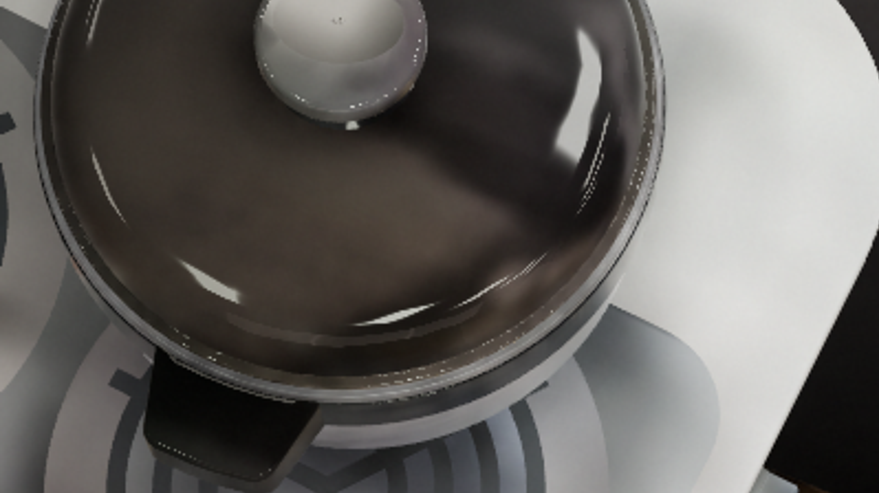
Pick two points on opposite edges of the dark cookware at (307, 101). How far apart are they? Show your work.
Actual size ≈ 11.9 cm
Endpoints: (39, 101), (655, 101)
Size in pixels = 655 − 39 = 616 px
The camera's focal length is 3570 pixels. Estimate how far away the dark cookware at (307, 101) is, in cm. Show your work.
Depth = focal length × actual size / size in pixels = 3570 × 11.9 / 616 = 69.0 cm
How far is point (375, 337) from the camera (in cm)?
67.3
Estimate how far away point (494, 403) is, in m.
0.719
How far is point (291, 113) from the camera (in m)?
0.681
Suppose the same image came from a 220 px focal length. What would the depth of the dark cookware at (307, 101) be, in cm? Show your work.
Depth = focal length × actual size / size in pixels = 220 × 11.9 / 616 = 4.2 cm
